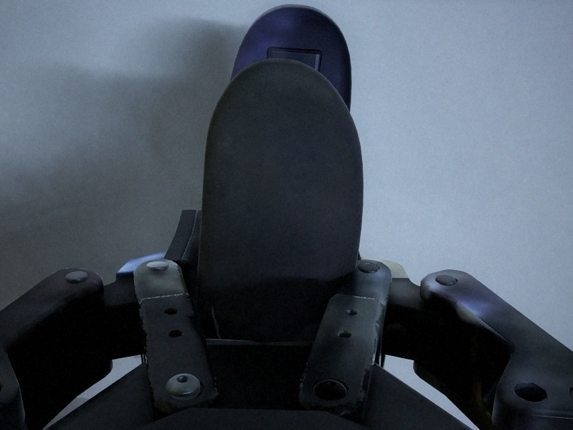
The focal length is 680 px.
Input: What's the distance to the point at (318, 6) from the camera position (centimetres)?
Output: About 23.8cm.
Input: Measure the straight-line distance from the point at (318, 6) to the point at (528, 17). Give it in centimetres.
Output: Somewhere around 7.4cm.
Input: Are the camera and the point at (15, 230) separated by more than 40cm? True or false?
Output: false
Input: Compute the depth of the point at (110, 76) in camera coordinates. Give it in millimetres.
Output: Roughly 247mm from the viewpoint.
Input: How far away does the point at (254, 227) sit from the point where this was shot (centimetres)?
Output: It's roughly 16.0cm from the lens.
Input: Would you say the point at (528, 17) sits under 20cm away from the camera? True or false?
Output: false
